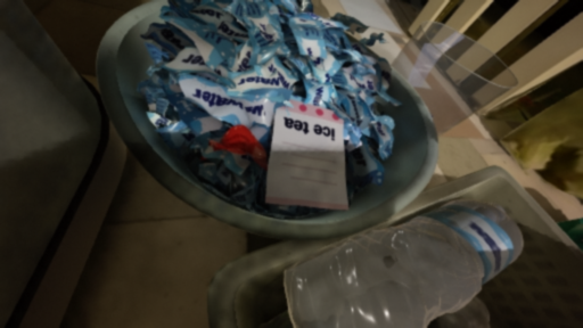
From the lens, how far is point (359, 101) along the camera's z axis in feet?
0.912

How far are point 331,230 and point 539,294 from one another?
1.151 ft

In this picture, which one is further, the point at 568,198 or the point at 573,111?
the point at 568,198

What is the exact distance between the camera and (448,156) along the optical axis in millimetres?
514

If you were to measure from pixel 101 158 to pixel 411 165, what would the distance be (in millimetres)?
356

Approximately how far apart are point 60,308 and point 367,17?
4.119 ft

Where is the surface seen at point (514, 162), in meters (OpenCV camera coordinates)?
(0.709, -0.005, 0.595)

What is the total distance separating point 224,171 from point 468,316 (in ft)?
1.159

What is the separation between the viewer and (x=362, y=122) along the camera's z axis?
27.7 cm

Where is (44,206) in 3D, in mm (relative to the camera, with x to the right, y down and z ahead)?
(-184, 32, 140)

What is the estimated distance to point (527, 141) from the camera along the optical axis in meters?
0.548

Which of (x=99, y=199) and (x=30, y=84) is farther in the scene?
(x=99, y=199)

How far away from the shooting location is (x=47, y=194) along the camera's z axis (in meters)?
0.141

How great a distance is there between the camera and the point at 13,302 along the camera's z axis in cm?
12.4

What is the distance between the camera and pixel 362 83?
273 millimetres

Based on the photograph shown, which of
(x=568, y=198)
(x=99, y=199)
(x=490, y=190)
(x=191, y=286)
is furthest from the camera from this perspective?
(x=568, y=198)

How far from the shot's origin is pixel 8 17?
0.117 meters
